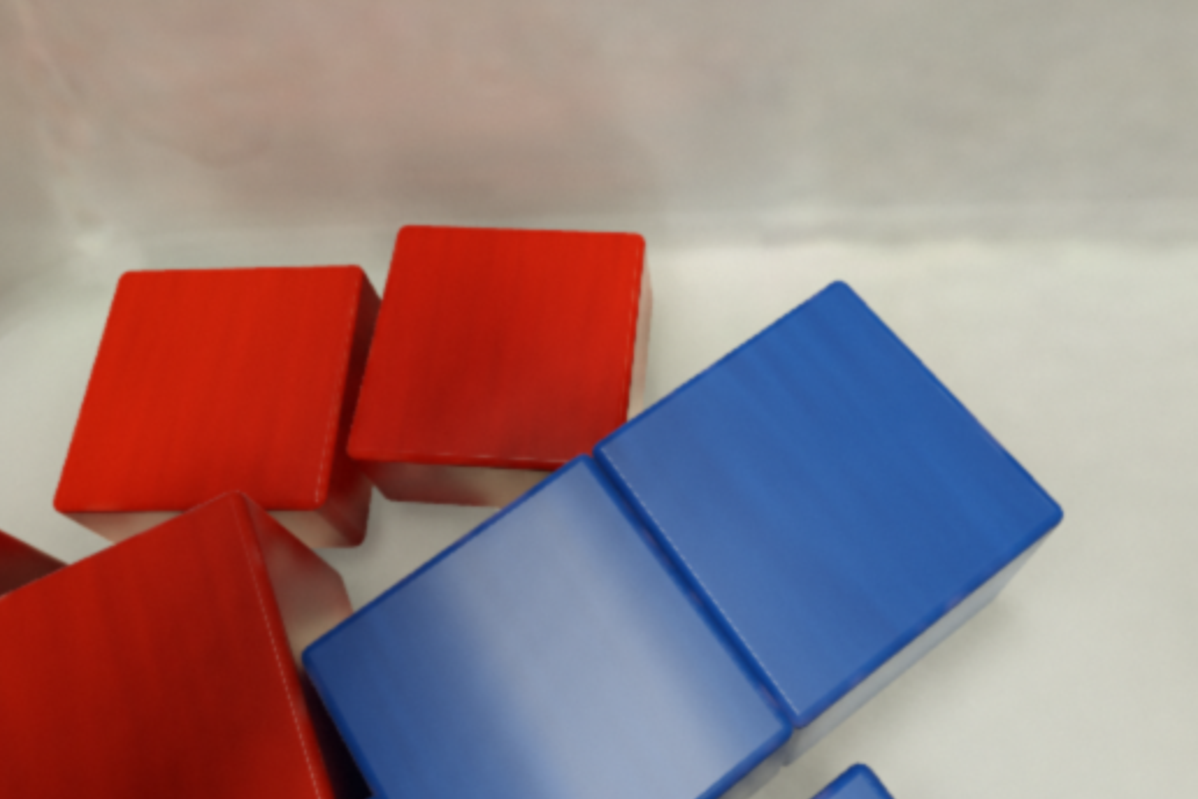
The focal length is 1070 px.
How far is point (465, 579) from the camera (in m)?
0.096
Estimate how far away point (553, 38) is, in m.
0.124
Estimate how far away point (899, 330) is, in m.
0.140
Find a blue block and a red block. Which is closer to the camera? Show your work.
Blue block: pixel (774, 495), depth ~ 9.8 cm
Red block: pixel (507, 314), depth ~ 12.7 cm
Depths: 9.8 < 12.7
Closer to the camera: blue block
